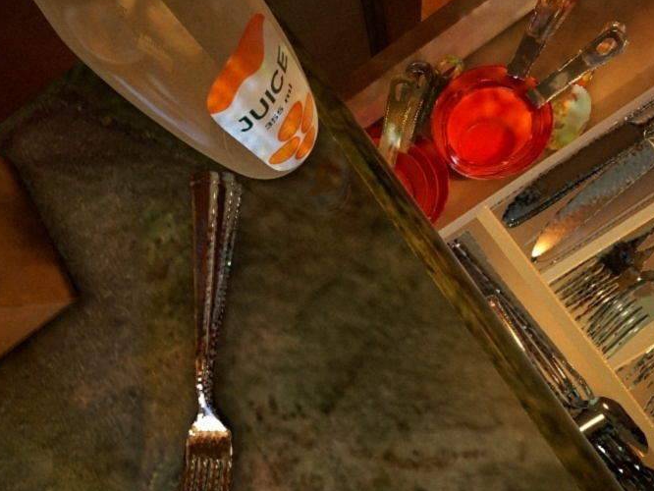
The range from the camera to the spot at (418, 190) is 36.0 centimeters.
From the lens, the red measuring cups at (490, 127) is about 37.2 centimeters away.
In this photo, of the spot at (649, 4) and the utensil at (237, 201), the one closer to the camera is the utensil at (237, 201).
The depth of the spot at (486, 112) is 36.4 centimeters.
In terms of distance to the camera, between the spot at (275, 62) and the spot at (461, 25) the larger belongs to the spot at (461, 25).
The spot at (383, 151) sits 34.0 centimeters from the camera.
